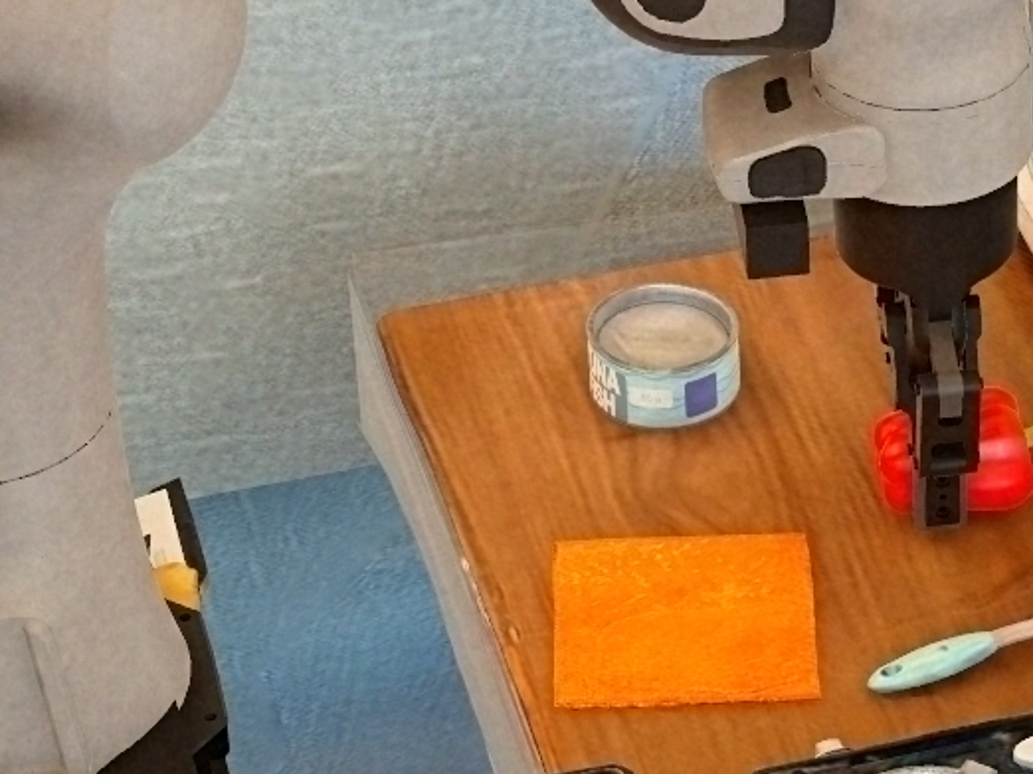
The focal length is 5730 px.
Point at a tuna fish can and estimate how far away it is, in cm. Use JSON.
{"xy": [667, 331], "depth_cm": 246.2}
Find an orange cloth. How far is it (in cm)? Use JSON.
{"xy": [717, 600], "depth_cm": 234.9}
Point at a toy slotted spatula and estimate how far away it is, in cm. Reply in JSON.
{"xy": [964, 656], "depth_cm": 230.0}
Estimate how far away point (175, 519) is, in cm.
240.5
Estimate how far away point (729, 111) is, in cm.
227.7
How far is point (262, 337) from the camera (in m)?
2.715
